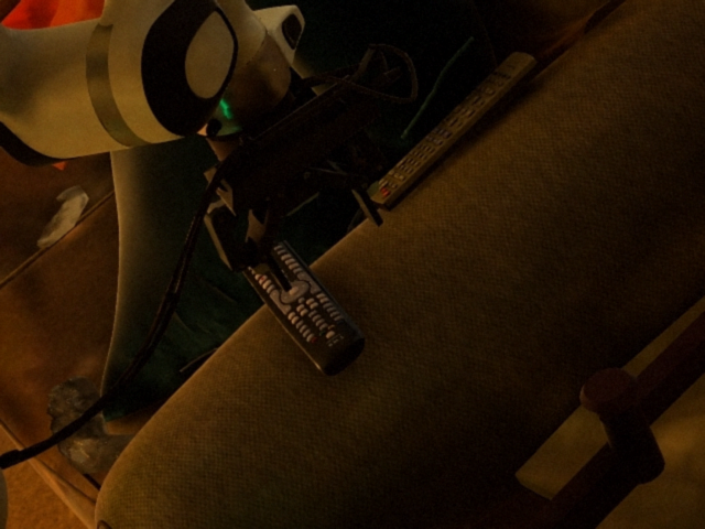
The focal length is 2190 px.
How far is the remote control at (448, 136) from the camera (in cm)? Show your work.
Real size: about 19.3 cm
Endpoints: (376, 206), (532, 56)
Size in the image = sqrt((532 - 376)^2 + (206 - 56)^2) = 216 px
Distance from the camera = focal length * real size / size in the image = 2190 * 19.3 / 216 = 195.7 cm
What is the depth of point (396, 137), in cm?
200.2
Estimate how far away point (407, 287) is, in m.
1.846
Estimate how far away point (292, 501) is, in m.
1.777
